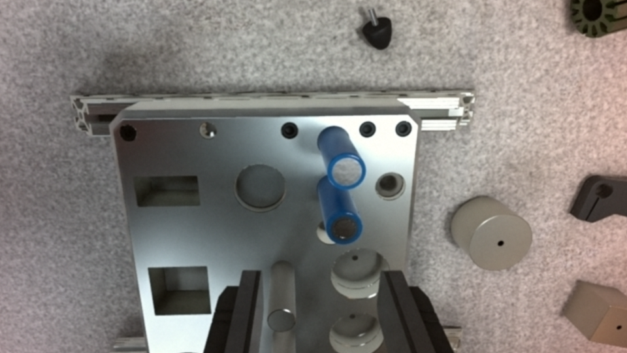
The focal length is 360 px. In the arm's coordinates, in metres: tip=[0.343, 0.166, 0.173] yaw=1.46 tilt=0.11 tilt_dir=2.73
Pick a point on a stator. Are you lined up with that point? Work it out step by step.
Stator: at (598, 2)
Spot straight below the gripper: (305, 188)
Error right in the image ≈ 0.199 m
Error up in the image ≈ 0.110 m
Image right, in the arm's axes = (cos(yaw), sin(yaw)) = (cos(1.46), sin(1.46)) = (0.111, 0.994)
Image up, in the arm's axes = (-sin(yaw), cos(yaw)) = (-0.994, 0.111)
Move = error right × image right + error up × image up = 0.199 × (0.111, 0.994) + 0.110 × (-0.994, 0.111) = (-0.087, 0.210) m
New position = tip + move = (0.343, 0.166) + (-0.087, 0.210) = (0.256, 0.376) m
Distance to move = √((-0.087)² + 0.210²) = 0.227 m
Lined up (within 0.02 m)? 0.227 ≥ 0.02, so no
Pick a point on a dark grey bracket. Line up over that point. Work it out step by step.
Dark grey bracket: at (619, 186)
Spot straight below the gripper: (305, 188)
Error right in the image ≈ 0.248 m
Error up in the image ≈ -0.025 m
Image right, in the arm's axes = (cos(yaw), sin(yaw)) = (cos(1.46), sin(1.46)) = (0.111, 0.994)
Image up, in the arm's axes = (-sin(yaw), cos(yaw)) = (-0.994, 0.111)
Move = error right × image right + error up × image up = 0.248 × (0.111, 0.994) + (-0.025) × (-0.994, 0.111) = (0.052, 0.244) m
New position = tip + move = (0.343, 0.166) + (0.052, 0.244) = (0.395, 0.410) m
Distance to move = √(0.052² + 0.244²) = 0.249 m
Lined up already (within 0.02 m)? 0.249 ≥ 0.02, so no
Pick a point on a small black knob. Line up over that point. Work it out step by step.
Small black knob: at (377, 34)
Spot straight below the gripper: (305, 188)
Error right in the image ≈ 0.048 m
Error up in the image ≈ 0.090 m
Image right, in the arm's axes = (cos(yaw), sin(yaw)) = (cos(1.46), sin(1.46)) = (0.111, 0.994)
Image up, in the arm's axes = (-sin(yaw), cos(yaw)) = (-0.994, 0.111)
Move = error right × image right + error up × image up = 0.048 × (0.111, 0.994) + 0.090 × (-0.994, 0.111) = (-0.084, 0.058) m
New position = tip + move = (0.343, 0.166) + (-0.084, 0.058) = (0.259, 0.224) m
Distance to move = √((-0.084)² + 0.058²) = 0.102 m
Lined up already (within 0.02 m)? 0.102 ≥ 0.02, so no
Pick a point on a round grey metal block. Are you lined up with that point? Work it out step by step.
Round grey metal block: at (492, 220)
Spot straight below the gripper: (305, 188)
Error right in the image ≈ 0.141 m
Error up in the image ≈ -0.043 m
Image right, in the arm's axes = (cos(yaw), sin(yaw)) = (cos(1.46), sin(1.46)) = (0.111, 0.994)
Image up, in the arm's axes = (-sin(yaw), cos(yaw)) = (-0.994, 0.111)
Move = error right × image right + error up × image up = 0.141 × (0.111, 0.994) + (-0.043) × (-0.994, 0.111) = (0.058, 0.135) m
New position = tip + move = (0.343, 0.166) + (0.058, 0.135) = (0.401, 0.301) m
Distance to move = √(0.058² + 0.135²) = 0.147 m
Lined up (within 0.02 m)? 0.147 ≥ 0.02, so no
